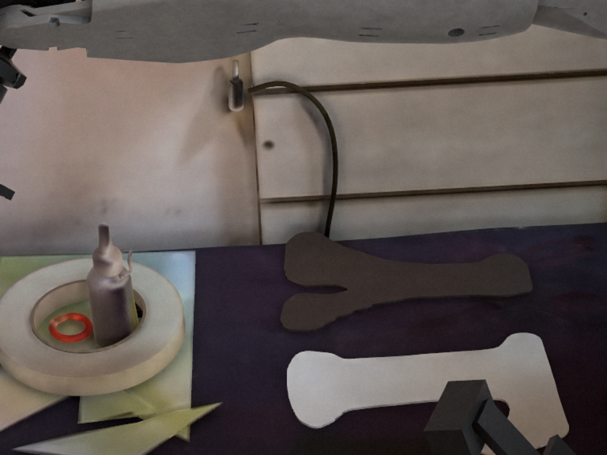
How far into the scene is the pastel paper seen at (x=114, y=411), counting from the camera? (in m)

1.52

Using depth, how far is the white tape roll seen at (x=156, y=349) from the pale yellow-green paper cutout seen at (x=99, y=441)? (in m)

0.08

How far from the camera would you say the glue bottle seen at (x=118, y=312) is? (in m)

1.55

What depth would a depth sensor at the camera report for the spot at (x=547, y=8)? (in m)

1.35

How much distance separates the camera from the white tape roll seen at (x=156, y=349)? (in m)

1.55

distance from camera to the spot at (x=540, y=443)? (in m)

1.49

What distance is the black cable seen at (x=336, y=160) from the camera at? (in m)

1.65

